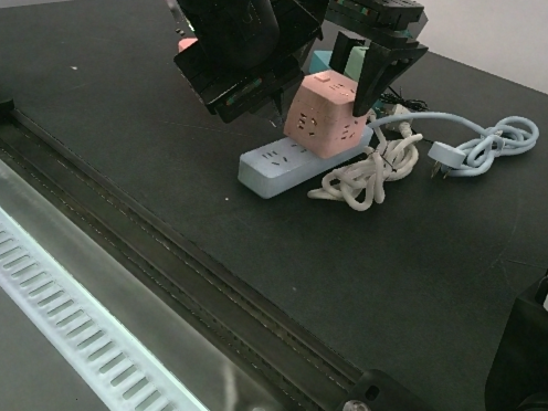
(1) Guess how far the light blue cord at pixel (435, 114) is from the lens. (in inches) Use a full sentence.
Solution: The camera sees the light blue cord at pixel (435, 114) at a depth of 22 inches.
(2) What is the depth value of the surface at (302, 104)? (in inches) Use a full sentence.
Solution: The depth of the surface at (302, 104) is 18 inches.
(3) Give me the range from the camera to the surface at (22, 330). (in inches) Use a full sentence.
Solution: From the lens, the surface at (22, 330) is about 11 inches away.
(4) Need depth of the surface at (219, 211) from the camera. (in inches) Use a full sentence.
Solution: The distance between the camera and the surface at (219, 211) comes out to 16 inches.
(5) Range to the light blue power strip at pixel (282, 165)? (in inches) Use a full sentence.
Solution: The light blue power strip at pixel (282, 165) appears at a camera distance of 17 inches.
